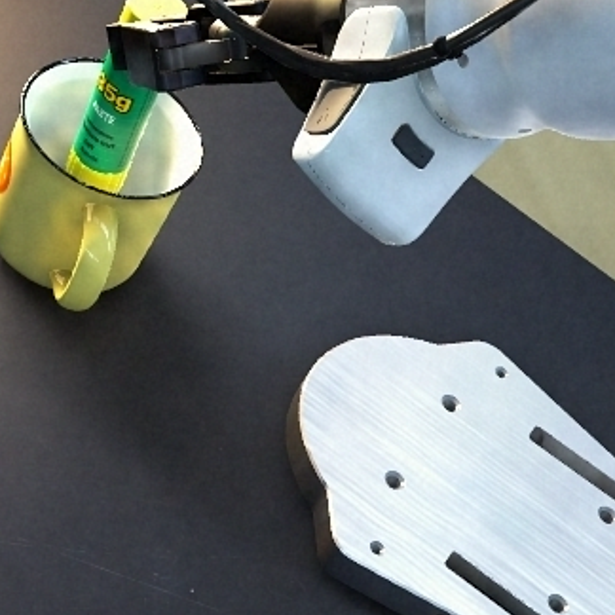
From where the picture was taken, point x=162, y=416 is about 39.0 inches away.
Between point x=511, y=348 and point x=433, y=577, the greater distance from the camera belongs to point x=511, y=348.
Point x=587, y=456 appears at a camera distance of 41.9 inches.
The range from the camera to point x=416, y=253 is 45.1 inches.
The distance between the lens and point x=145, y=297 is 40.9 inches.
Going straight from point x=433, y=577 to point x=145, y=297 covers 8.4 inches.
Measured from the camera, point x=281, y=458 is 39.5 inches away.
